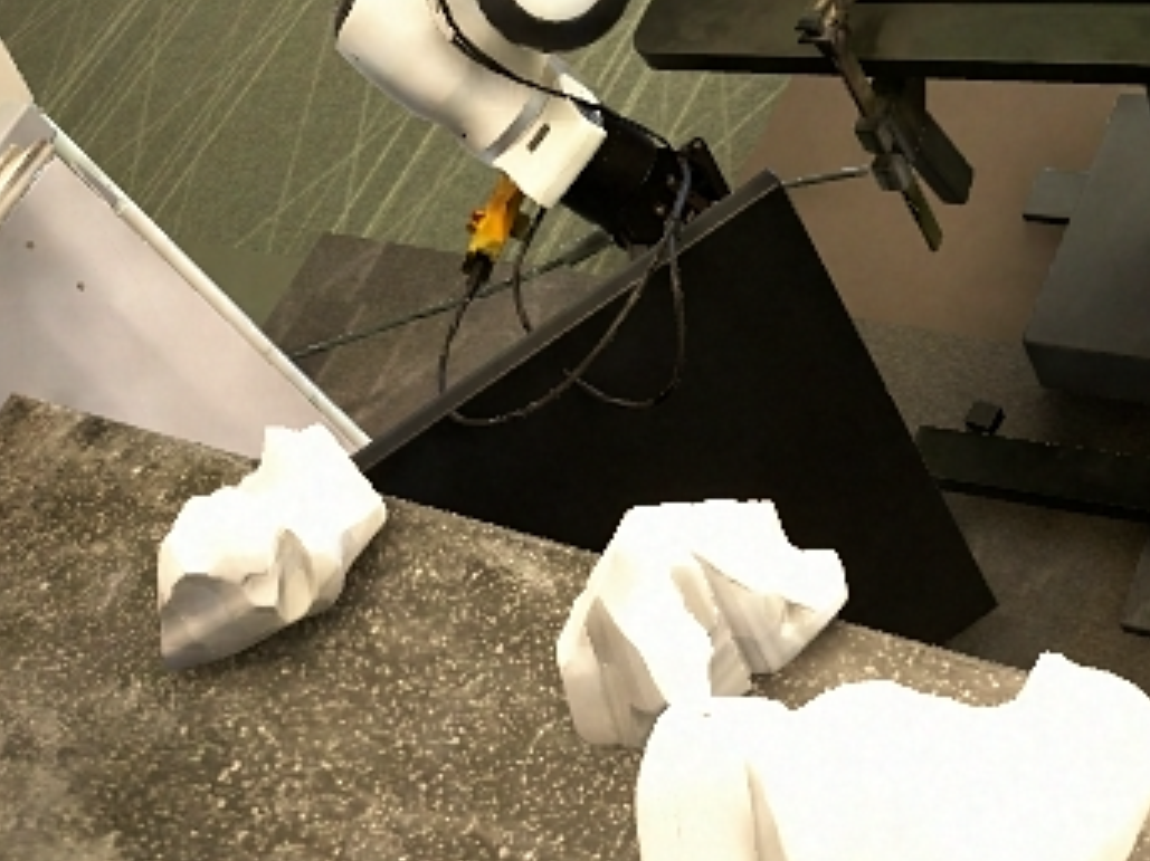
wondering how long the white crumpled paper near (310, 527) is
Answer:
120 millimeters
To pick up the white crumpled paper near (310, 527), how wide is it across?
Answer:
76 millimeters
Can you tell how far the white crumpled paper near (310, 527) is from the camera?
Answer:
724 millimeters
